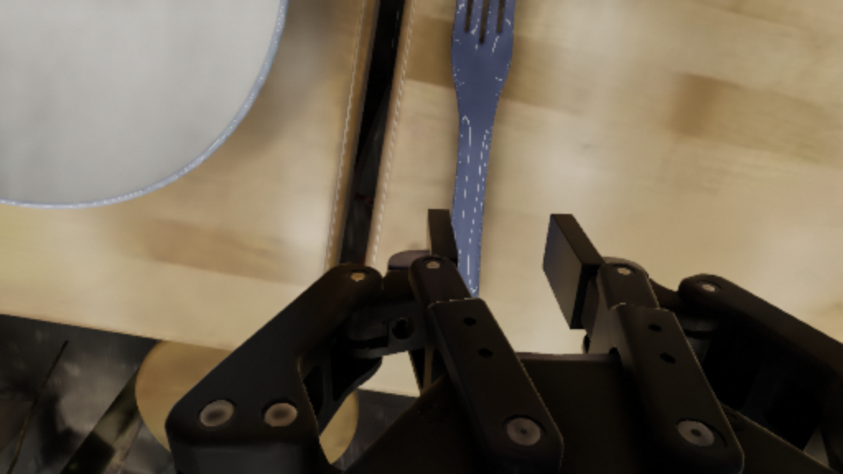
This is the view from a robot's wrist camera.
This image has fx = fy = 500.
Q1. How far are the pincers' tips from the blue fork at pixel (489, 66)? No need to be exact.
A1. around 8 centimetres

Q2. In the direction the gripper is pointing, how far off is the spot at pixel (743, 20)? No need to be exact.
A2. around 7 centimetres

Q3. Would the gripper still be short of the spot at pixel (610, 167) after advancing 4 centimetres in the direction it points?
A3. yes

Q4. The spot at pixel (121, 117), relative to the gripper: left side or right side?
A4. left

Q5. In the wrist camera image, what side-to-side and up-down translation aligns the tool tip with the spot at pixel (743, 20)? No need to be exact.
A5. right by 11 centimetres, then up by 7 centimetres

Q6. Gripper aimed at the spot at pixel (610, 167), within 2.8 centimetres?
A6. no

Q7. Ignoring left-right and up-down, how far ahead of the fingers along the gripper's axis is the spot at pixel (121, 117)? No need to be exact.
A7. around 3 centimetres

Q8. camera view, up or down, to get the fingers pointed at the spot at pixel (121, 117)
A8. up

